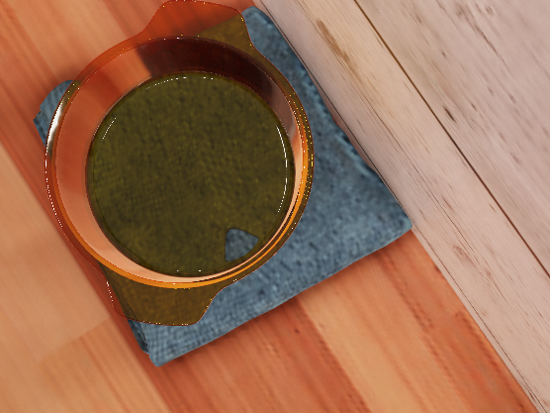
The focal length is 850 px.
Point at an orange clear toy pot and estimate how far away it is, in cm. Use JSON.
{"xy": [159, 166], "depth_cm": 30.3}
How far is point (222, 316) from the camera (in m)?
0.298
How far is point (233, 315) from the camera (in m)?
0.298
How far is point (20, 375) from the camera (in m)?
0.303
